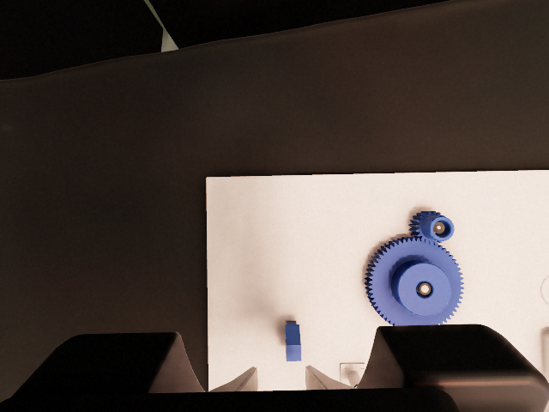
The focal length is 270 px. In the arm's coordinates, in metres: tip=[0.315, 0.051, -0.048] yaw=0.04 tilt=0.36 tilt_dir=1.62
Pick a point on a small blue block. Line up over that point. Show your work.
Small blue block: at (291, 355)
Spot straight below the gripper: (280, 331)
Offset right in the picture ≈ 0.006 m
Offset up in the picture ≈ -0.003 m
Picture right, in the arm's axes = (cos(yaw), sin(yaw)) = (cos(0.04), sin(0.04)) = (0.999, 0.040)
Picture up, in the arm's axes = (-sin(yaw), cos(yaw)) = (-0.040, 0.999)
Move = offset right × picture right + offset up × picture up = 0.006 × (0.999, 0.040) + (-0.003) × (-0.040, 0.999) = (0.006, -0.003) m
Target = tip + move = (0.315, 0.051) + (0.006, -0.003) = (0.321, 0.048) m
Distance to move = √(0.006² + (-0.003)²) = 0.007 m
Already lined up (within 0.02 m)? 0.007 < 0.02, so yes
